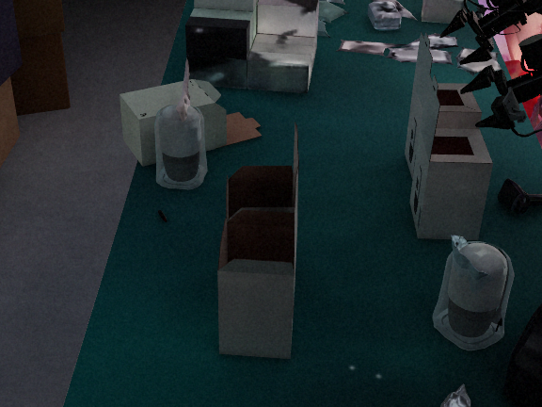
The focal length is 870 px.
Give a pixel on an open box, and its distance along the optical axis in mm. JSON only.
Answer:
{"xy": [454, 161], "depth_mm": 2068}

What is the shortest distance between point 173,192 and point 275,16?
87.6 cm

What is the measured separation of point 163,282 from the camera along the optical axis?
6.672 feet

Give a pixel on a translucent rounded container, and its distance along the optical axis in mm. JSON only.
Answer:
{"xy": [181, 167], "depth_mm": 2316}

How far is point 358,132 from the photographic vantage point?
2631mm

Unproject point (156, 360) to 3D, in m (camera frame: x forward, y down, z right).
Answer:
(1.823, 0.330, -0.241)

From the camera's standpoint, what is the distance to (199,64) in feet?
9.251

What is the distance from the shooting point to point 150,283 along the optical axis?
2.030 m

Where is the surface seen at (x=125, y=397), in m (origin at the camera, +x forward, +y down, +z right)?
(1.737, 0.389, -0.292)

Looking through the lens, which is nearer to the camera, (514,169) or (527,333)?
(527,333)

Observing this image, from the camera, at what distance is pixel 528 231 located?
223.1 cm

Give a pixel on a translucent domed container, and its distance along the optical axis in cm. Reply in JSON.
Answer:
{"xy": [470, 300], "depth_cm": 180.2}

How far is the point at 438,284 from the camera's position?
6.715 feet

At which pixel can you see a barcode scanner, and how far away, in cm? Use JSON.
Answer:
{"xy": [517, 203], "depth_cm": 226.2}

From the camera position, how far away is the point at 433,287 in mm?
2038

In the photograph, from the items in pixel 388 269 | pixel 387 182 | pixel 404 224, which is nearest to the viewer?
pixel 388 269

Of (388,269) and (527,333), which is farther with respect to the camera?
(388,269)

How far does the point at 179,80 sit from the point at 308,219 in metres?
0.884

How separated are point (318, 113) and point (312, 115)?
2.2cm

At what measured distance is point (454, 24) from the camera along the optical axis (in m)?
2.288

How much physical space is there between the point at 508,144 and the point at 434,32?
0.821 metres
